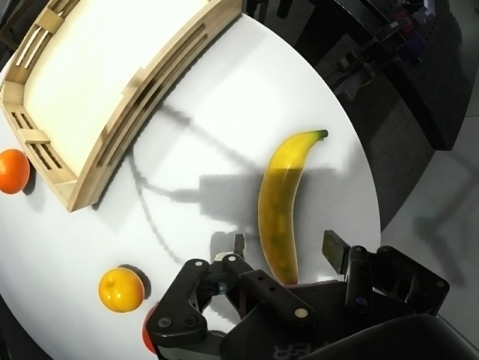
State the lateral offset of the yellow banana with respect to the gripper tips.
Left 0.1 cm
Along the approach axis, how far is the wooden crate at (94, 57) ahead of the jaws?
6.1 cm
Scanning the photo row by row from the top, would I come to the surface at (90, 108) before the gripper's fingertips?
Yes
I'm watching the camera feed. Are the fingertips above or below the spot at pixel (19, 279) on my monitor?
Above
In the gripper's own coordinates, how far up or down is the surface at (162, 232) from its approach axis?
Down 2.2 cm
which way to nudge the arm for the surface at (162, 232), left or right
Left
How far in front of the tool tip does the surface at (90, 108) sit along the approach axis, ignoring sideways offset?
5.9 cm
